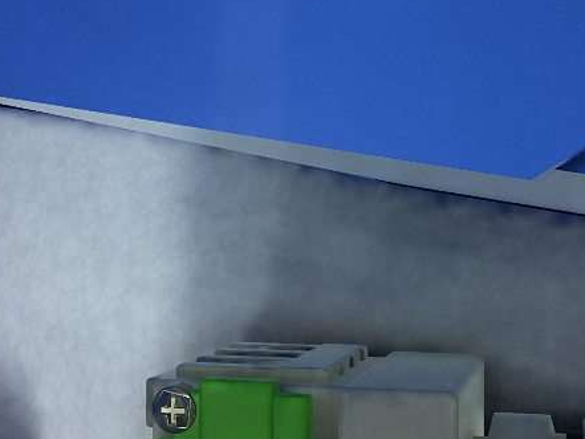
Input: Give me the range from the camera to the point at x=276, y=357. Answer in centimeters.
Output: Roughly 12.2 cm from the viewpoint.
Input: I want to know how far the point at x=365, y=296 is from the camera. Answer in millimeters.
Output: It's 137 mm away.
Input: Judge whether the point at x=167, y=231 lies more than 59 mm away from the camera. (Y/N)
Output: Y
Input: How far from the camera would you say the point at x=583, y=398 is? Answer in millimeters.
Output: 128 mm, roughly.
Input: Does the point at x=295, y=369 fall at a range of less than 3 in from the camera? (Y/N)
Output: N
